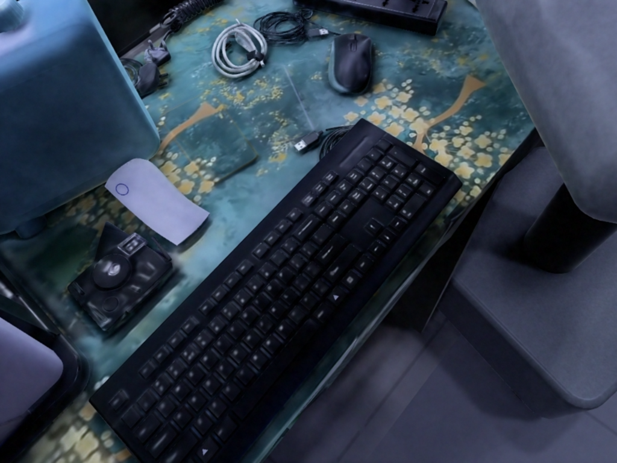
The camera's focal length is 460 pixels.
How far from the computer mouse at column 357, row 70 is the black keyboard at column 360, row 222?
23.3 cm

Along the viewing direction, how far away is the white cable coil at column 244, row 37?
66.7 cm

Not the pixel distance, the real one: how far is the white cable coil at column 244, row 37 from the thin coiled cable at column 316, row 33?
10.8 cm

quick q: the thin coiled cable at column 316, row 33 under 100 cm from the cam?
Yes

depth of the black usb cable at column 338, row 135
58.6 cm

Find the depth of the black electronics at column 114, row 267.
51.3 cm

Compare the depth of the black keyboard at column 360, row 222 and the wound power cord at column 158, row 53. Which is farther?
The wound power cord

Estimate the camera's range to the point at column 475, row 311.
103.0 cm

